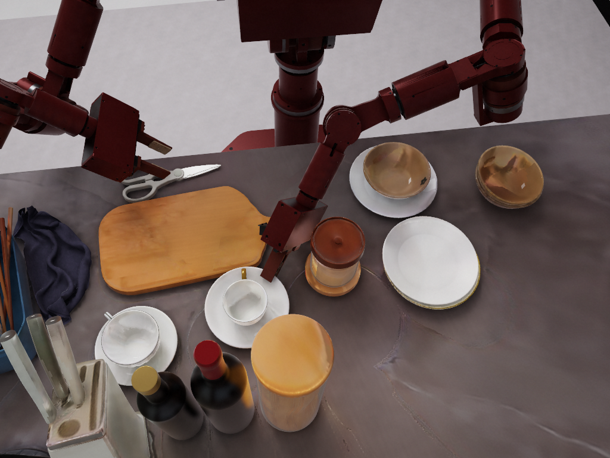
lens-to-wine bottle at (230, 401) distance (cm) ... 66.4
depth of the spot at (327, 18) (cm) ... 109.8
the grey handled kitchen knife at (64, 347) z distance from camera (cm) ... 65.8
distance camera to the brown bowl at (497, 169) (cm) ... 108.1
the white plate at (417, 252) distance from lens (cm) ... 99.4
